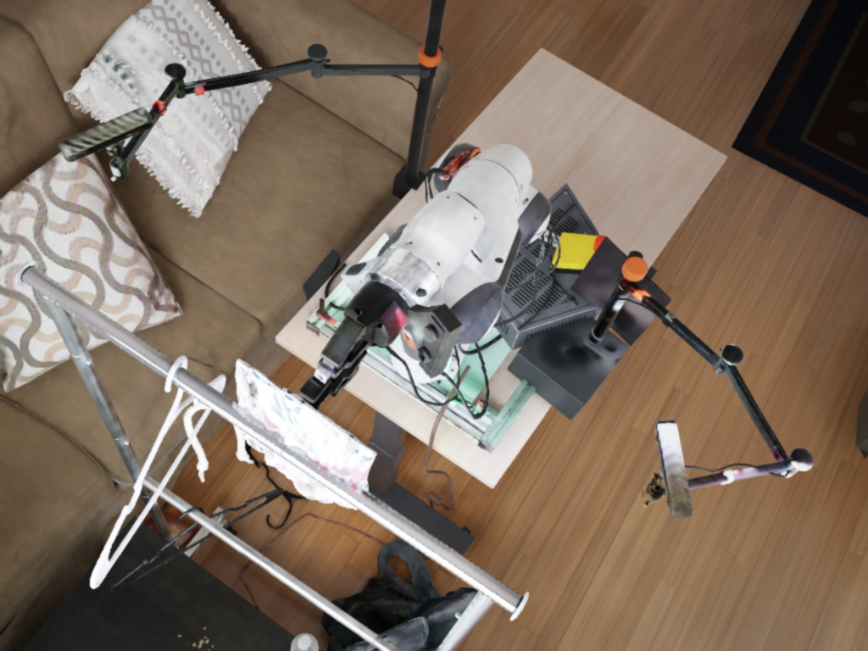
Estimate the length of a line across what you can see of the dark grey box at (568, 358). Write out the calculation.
Actual size ≈ 18.6 cm
Endpoints: (536, 333), (600, 384)
Apparent size = √((600 − 536)² + (384 − 333)²) = 82 px
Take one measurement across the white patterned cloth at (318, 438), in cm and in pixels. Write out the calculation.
Actual size ≈ 19.9 cm
Endpoints: (235, 379), (368, 474)
Apparent size = √((368 − 235)² + (474 − 379)²) = 163 px
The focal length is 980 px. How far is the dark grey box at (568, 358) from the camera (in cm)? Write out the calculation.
Distance = focal length × actual size ÷ apparent size = 980 × 18.6 ÷ 82 = 222.3 cm
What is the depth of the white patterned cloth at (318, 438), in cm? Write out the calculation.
Distance = focal length × actual size ÷ apparent size = 980 × 19.9 ÷ 163 = 119.6 cm
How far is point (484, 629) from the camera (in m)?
2.76
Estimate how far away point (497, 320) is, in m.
2.28
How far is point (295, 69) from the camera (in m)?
2.11
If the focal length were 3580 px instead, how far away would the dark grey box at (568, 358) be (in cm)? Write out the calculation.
Distance = focal length × actual size ÷ apparent size = 3580 × 18.6 ÷ 82 = 812.0 cm
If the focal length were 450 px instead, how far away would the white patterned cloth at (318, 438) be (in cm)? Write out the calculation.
Distance = focal length × actual size ÷ apparent size = 450 × 19.9 ÷ 163 = 54.9 cm
